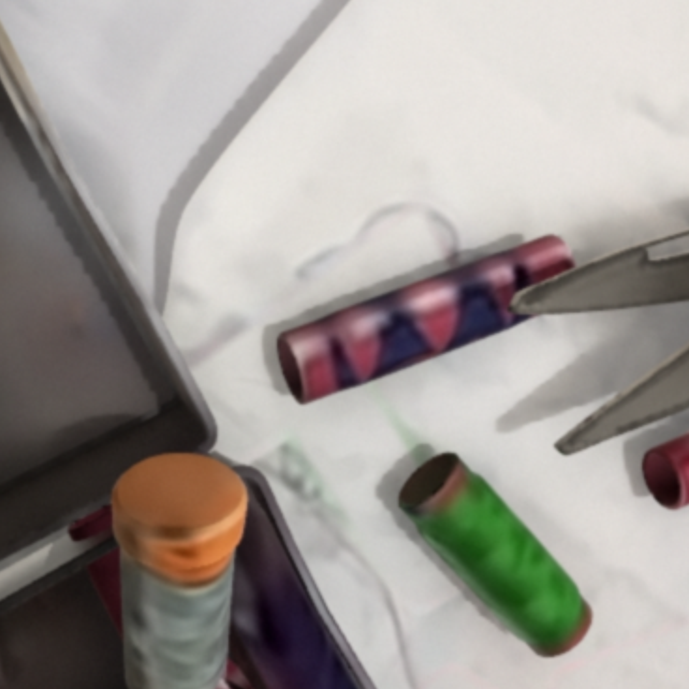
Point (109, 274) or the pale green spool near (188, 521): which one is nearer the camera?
the pale green spool near (188, 521)
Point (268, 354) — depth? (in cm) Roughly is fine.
about 18 cm
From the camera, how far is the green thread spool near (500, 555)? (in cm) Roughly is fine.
about 18 cm
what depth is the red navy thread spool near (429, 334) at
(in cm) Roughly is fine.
about 17 cm
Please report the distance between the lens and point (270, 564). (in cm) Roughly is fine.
about 15 cm
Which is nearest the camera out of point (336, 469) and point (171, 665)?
point (171, 665)
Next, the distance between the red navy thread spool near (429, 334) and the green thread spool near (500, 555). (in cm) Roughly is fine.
about 5 cm
